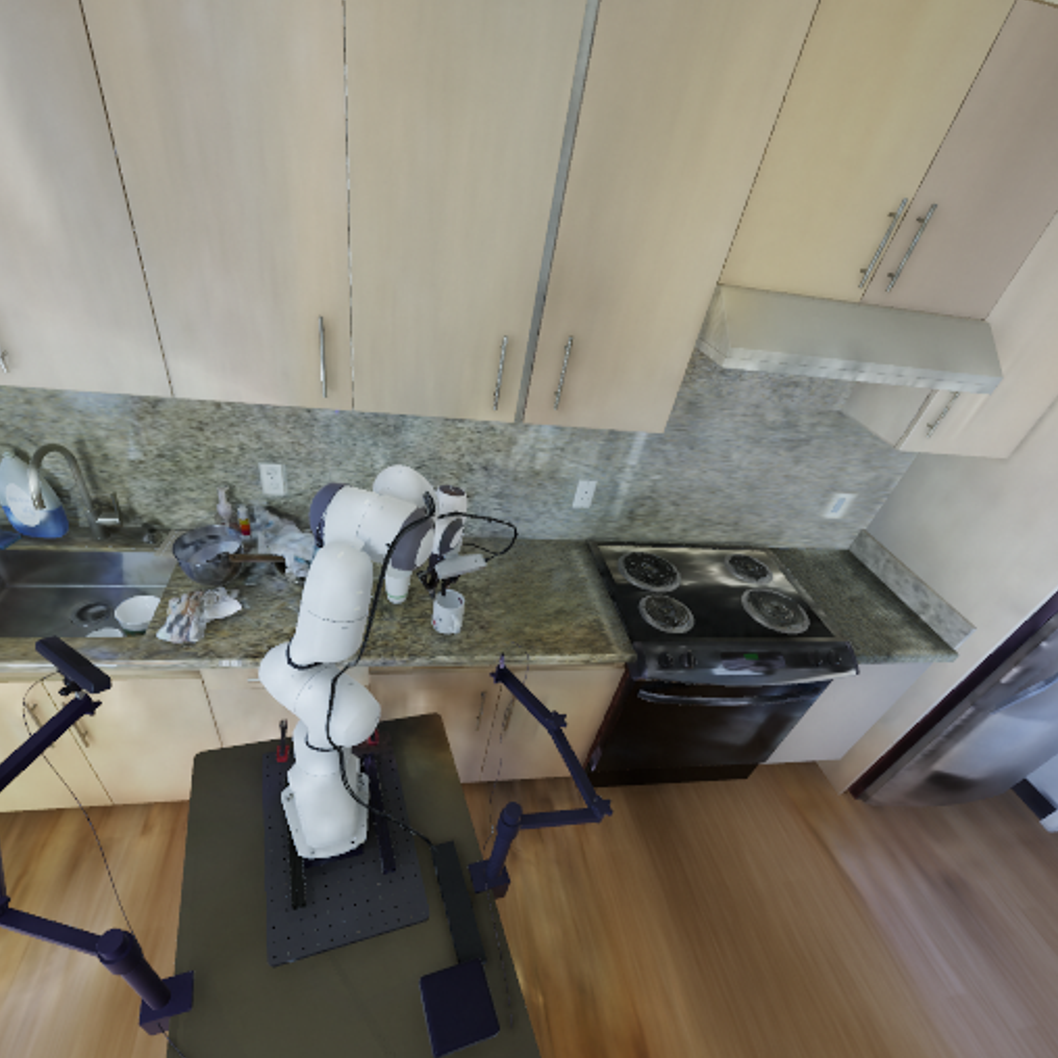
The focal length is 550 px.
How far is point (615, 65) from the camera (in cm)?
103.5
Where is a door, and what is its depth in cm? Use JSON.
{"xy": [942, 240], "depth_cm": 133.0}
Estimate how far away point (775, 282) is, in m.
1.34
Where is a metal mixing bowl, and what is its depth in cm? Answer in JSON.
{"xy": [196, 540], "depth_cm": 169.4}
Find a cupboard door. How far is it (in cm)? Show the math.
Position in the image: (196, 155)
Endpoints: (129, 205), (347, 200)
Apparent span = √((347 − 129)² + (205 − 200)²) = 218 px
Actual span ≈ 41.3 cm
Distance = focal length × actual span ÷ apparent span = 550 × 41.3 ÷ 218 = 104.2 cm
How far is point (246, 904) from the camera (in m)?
1.09
